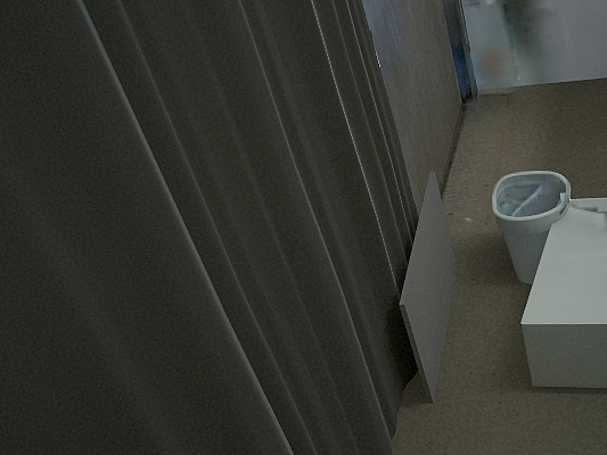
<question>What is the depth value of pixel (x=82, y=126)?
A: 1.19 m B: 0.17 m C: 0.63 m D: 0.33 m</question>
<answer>A</answer>
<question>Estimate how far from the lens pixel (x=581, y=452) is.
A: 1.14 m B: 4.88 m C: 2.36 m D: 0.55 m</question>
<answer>C</answer>
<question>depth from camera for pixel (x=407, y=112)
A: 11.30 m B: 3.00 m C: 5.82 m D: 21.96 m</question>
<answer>B</answer>
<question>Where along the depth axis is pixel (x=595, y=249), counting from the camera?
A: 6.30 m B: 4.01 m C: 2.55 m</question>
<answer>C</answer>
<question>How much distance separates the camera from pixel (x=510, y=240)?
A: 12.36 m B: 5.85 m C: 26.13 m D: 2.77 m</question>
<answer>D</answer>
